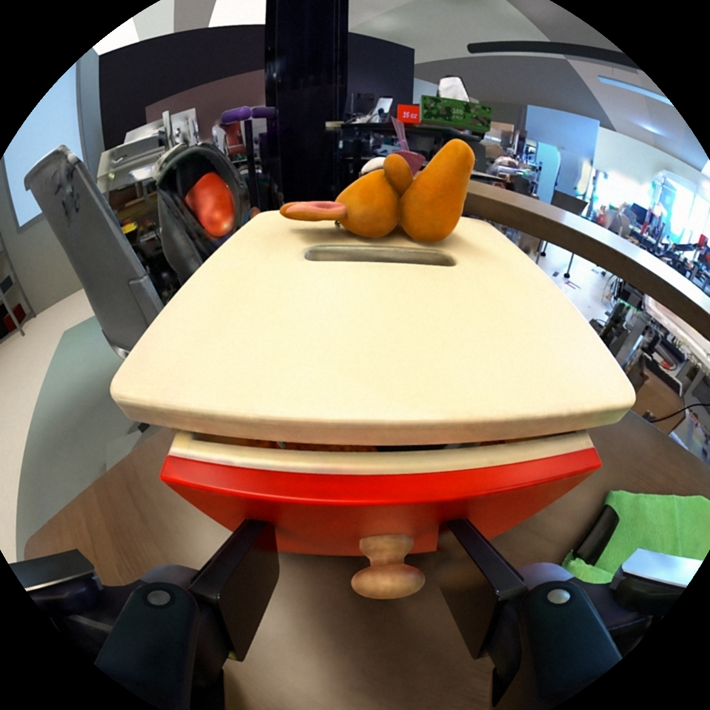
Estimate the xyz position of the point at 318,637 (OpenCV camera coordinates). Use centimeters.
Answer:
(-1.7, 13.2, 8.2)

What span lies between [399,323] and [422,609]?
13.6 centimetres

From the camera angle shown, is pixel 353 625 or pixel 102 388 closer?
pixel 353 625

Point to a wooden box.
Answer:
[248, 369]

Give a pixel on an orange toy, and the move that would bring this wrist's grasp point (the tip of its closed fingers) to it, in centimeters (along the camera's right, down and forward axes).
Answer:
(376,197), offset (0.8, -11.7, 2.7)

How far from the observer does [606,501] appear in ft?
0.38

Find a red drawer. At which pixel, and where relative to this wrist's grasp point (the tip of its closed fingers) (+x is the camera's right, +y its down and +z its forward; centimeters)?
(204, 472), offset (-3.4, -3.1, -1.6)

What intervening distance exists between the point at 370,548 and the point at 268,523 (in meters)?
0.03

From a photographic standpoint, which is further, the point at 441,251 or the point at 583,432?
the point at 441,251

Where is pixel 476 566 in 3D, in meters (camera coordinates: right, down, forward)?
(0.024, 0.042, 0.040)

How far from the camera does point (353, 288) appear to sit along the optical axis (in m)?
0.08

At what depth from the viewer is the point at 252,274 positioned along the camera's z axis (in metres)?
0.09

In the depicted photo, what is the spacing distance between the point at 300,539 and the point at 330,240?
0.12 meters

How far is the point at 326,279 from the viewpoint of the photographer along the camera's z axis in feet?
0.29

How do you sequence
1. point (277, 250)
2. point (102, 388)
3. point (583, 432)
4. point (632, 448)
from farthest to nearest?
point (102, 388) → point (632, 448) → point (277, 250) → point (583, 432)

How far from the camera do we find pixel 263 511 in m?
0.06

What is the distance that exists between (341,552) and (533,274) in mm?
145

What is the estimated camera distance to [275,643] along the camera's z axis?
0.08m

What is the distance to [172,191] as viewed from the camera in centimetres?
47.2

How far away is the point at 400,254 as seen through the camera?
0.11 metres
